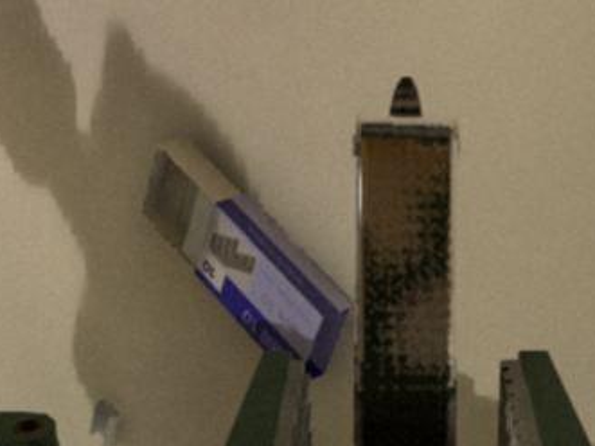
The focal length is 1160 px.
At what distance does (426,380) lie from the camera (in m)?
0.167

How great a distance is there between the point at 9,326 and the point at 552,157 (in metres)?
0.303

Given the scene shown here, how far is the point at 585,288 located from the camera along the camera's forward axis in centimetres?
25.7

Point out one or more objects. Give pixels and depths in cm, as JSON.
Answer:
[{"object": "purple-tipped stapler", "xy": [416, 276], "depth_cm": 16.6}]

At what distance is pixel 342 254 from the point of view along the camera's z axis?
0.318 m

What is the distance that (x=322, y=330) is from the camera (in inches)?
13.05

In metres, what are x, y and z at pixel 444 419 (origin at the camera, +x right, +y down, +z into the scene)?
(0.021, 0.029, 0.167)

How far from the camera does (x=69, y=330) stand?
1.491ft

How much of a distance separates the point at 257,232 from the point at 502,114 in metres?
0.094

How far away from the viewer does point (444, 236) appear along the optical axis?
0.542 ft

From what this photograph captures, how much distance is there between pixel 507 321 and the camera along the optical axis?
0.911 feet

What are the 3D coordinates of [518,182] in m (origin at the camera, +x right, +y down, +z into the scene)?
(0.051, -0.009, 0.264)

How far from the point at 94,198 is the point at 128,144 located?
35mm

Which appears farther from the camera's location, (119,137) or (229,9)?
(119,137)

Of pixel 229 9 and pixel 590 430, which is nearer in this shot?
pixel 590 430

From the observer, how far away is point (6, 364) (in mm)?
507

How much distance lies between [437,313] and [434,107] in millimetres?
120

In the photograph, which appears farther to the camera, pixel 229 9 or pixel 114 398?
pixel 114 398
